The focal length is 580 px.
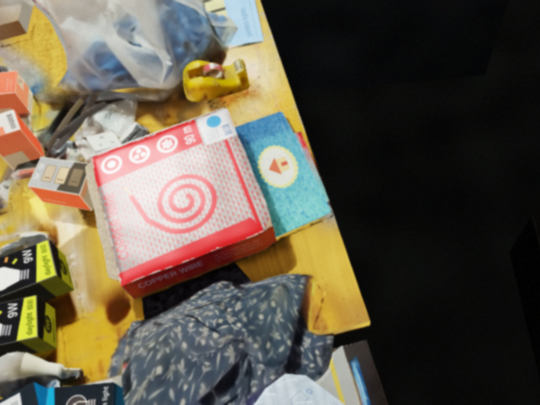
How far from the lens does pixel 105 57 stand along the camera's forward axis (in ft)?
3.025

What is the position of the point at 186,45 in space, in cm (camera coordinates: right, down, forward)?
(-13.8, -25.8, 95.4)

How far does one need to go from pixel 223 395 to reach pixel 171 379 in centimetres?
6.4

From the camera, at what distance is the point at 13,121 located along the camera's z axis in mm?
876

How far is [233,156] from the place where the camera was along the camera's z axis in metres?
0.841

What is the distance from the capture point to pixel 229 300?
0.744m

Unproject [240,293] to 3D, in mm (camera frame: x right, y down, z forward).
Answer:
(-38, 118, 753)

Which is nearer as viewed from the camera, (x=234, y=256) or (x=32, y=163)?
(x=234, y=256)

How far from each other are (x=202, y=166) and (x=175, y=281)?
0.168 metres

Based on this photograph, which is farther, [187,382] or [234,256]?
[234,256]

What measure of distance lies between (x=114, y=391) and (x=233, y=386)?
140 mm

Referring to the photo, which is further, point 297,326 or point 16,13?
point 16,13

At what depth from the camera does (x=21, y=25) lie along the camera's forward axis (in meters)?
1.081

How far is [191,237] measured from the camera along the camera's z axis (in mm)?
785

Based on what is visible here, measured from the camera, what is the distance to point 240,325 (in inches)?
28.01

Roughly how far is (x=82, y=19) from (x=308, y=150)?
40.7 centimetres

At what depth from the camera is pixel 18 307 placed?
761 mm
